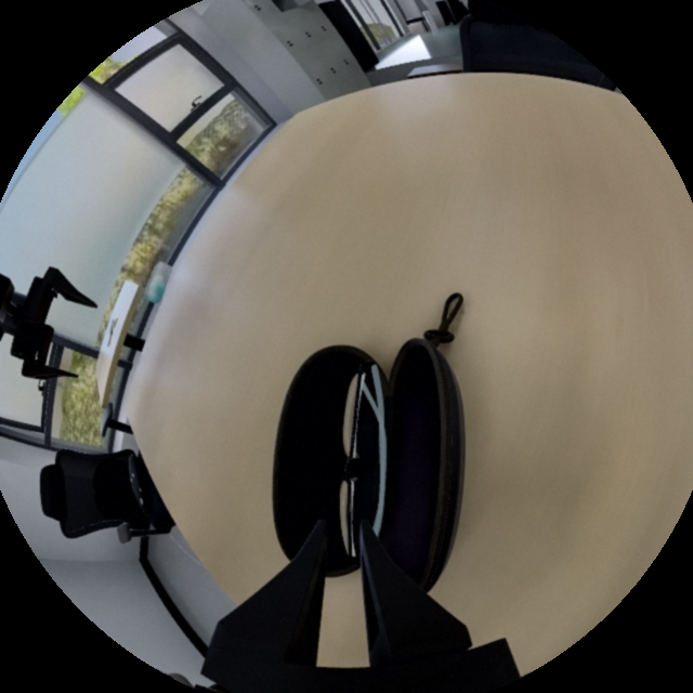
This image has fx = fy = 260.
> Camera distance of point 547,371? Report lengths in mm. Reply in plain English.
Close to 135 mm.
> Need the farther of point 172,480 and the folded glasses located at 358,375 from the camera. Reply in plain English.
My answer is point 172,480.
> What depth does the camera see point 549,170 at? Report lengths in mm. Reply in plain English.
Around 165 mm.
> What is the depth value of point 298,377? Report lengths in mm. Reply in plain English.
That's 160 mm.
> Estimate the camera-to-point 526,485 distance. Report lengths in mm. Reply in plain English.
The depth is 120 mm.
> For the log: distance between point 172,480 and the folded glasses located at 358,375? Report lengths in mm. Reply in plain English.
They're about 348 mm apart.
